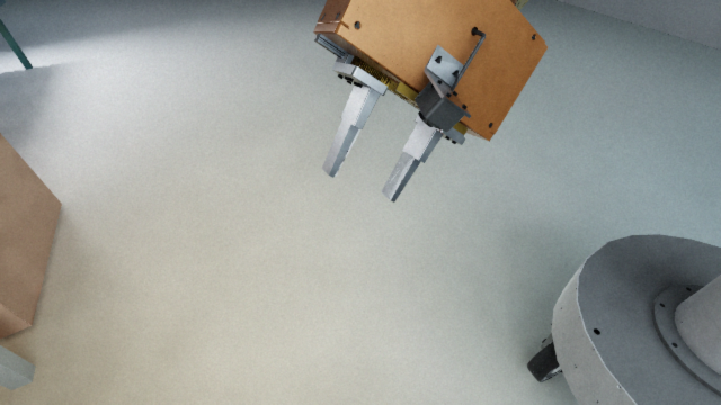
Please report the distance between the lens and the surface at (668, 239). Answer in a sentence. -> The camera is 825 mm from the surface at (668, 239).
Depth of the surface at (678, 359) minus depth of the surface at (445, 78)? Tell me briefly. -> Roughly 380 mm farther from the camera.
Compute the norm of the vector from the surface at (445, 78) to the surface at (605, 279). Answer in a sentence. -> I'd say 750 mm.
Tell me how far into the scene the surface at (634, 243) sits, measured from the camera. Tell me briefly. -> Maybe 816 mm.
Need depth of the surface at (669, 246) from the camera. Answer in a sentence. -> The camera is 807 mm from the surface at (669, 246).
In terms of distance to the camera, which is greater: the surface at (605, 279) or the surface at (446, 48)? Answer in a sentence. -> The surface at (605, 279) is further.
